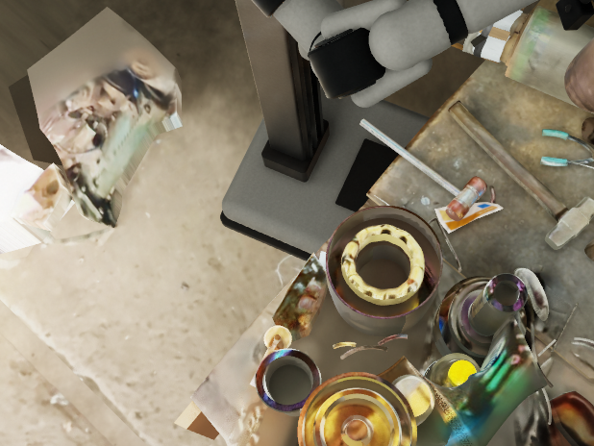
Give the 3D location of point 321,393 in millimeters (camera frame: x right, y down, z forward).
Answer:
(34, 235, 1227)

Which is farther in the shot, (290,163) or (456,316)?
(290,163)

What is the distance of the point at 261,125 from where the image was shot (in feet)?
8.038

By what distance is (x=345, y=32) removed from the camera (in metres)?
1.037

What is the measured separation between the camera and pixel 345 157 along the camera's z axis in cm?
239.5

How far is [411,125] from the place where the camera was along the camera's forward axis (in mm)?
2410

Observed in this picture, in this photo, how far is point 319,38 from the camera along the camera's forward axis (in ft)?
3.958

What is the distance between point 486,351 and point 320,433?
35.4 cm

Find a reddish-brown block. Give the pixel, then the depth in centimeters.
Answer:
(581, 435), 144.2 centimeters

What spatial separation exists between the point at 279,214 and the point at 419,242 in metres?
0.932

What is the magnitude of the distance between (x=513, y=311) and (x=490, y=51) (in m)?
0.548

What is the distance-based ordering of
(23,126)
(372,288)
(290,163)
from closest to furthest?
(372,288), (290,163), (23,126)

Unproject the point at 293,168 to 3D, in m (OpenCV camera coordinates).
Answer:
(-0.009, -0.140, 2.311)

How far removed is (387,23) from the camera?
0.999 meters

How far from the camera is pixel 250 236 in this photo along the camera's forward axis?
97.50 inches

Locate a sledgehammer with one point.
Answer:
(565, 216)

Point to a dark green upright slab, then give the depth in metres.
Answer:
[479, 415], 1.200 metres

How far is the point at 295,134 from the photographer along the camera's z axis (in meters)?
2.149

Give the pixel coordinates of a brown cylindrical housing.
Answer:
(379, 285)

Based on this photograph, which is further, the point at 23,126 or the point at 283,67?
the point at 23,126

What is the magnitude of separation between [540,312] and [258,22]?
2.407ft
